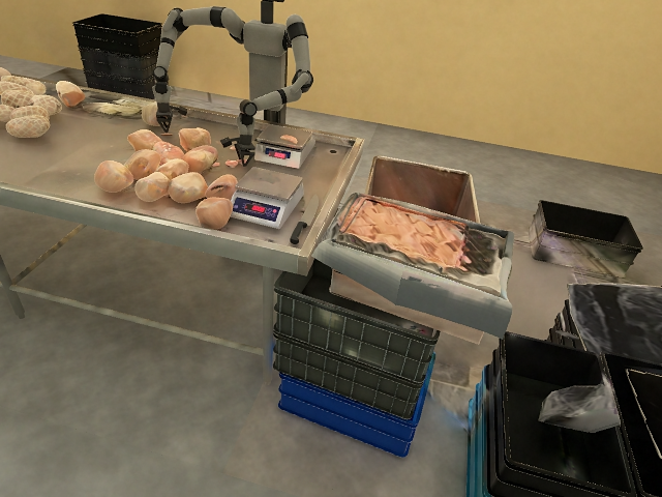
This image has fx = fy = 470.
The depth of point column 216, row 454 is 6.3 feet.
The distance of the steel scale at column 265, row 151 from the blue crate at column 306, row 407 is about 3.8 feet.
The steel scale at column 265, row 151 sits 7.2 feet from the camera.
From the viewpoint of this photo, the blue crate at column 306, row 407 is 6.6 feet away.
